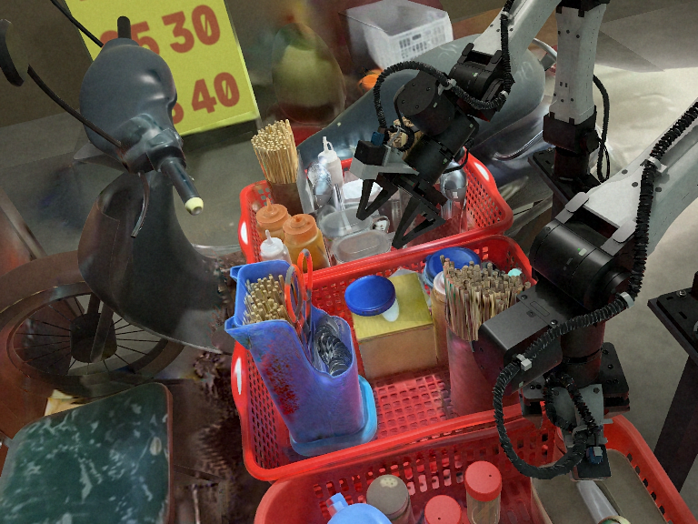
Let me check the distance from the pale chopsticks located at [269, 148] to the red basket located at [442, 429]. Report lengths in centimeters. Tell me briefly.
Roughly 55.8 centimetres in a straight line.

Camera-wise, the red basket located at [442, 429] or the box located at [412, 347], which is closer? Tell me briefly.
The closer one is the red basket.

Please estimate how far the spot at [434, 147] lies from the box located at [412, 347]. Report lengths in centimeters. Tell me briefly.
Close to 30.3 centimetres.

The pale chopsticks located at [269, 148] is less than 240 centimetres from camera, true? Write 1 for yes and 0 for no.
1

